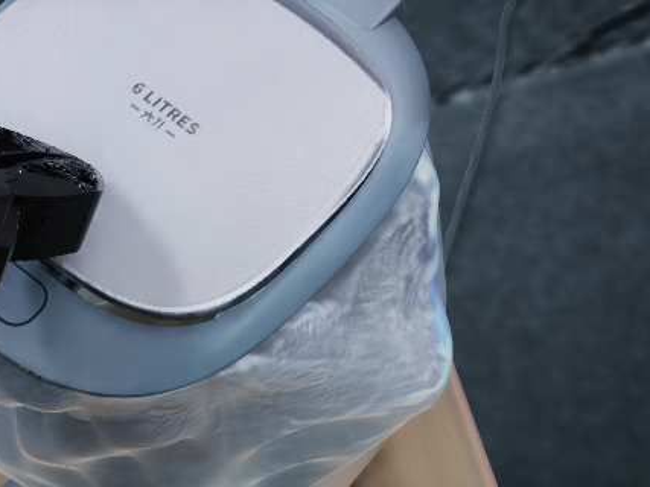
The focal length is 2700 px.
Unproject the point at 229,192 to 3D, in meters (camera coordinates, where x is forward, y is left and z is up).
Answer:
(1.055, 0.037, 0.020)

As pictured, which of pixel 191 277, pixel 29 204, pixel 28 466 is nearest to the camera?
pixel 29 204

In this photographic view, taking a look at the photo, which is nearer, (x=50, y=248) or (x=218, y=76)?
(x=50, y=248)

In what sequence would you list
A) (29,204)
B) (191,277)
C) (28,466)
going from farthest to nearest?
(28,466) → (191,277) → (29,204)

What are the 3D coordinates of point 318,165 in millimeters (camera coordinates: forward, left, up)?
(1061, 2, 31)

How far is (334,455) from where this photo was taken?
1115 millimetres

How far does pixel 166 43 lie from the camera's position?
1.09m

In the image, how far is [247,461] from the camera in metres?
1.10

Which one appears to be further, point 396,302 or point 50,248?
point 396,302

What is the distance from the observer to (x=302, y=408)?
1075 millimetres

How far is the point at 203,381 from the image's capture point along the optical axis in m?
1.04

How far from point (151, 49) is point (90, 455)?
16.5 cm

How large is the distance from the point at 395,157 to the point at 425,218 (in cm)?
3.1

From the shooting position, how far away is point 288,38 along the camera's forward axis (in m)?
1.09

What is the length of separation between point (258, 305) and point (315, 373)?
44 mm

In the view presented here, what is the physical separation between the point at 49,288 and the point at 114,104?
0.266 ft

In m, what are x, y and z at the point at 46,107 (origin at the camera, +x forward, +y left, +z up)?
(1.077, 0.111, 0.054)

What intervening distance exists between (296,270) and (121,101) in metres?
0.10

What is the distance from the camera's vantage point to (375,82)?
1083 millimetres

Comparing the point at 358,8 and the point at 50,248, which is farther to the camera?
the point at 358,8

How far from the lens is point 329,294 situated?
106.0cm

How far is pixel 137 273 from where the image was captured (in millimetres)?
1039

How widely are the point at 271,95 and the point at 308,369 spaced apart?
111 millimetres
